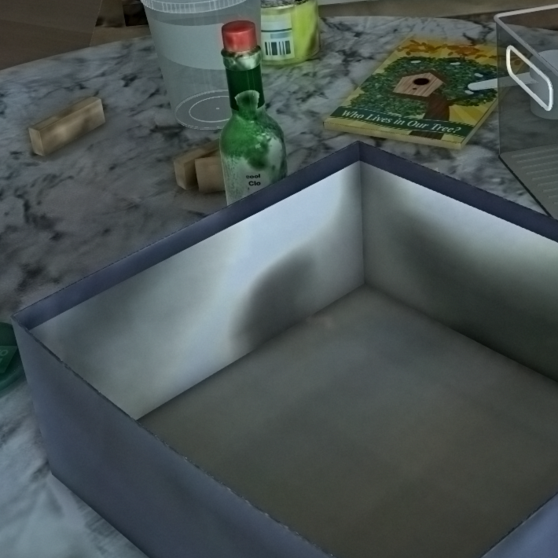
[request] How far is the green bottle @ (245, 166) from me, looking through this camera?
[reply] About 882 mm.
[request] hey which is further back, the dark shoe box @ (526, 420) or the yellow book @ (402, 101)
[reply] The yellow book.
[request] What is the distance between the green bottle @ (245, 166) and the yellow book @ (402, 101), measured point to point?
[reply] About 277 mm.
[request] Let me check the distance from the dark shoe box @ (526, 420) to the spot at (479, 155).
[reply] About 344 mm.
[request] What distance is the spot at (173, 438) from the camera at?
[reply] About 759 mm.
[request] distance from camera to the spot at (525, 324)?
[reply] About 768 mm.
[request] How far is the spot at (138, 324) from me, looking through this camera?
[reply] About 748 mm.
